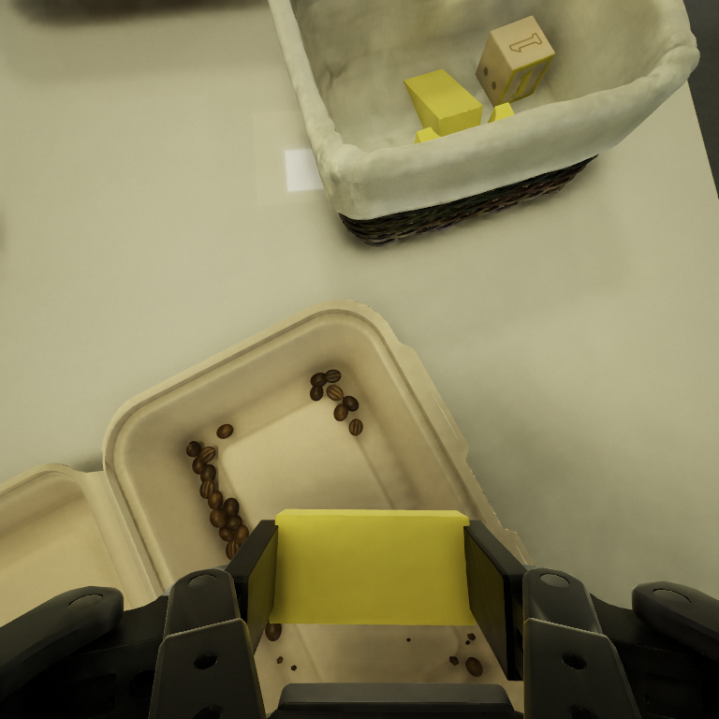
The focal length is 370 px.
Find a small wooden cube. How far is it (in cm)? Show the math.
Location: (503, 77)
Edges: (495, 29), (532, 94)
Size in the image = sqrt((532 - 495)**2 + (94 - 29)**2) = 75 px
Physical size ~ 4.7 cm
Depth = focal length * physical size / size in the image = 370 * 4.7 / 75 = 23.2 cm
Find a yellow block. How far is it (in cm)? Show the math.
Location: (378, 547)
Edges: (276, 566), (466, 568)
Size in the image = sqrt((466 - 276)**2 + (568 - 566)**2) = 190 px
Physical size ~ 5.6 cm
Depth = focal length * physical size / size in the image = 370 * 5.6 / 190 = 10.9 cm
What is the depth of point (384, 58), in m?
0.25
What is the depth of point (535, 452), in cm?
22.7
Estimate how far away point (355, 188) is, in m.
0.17
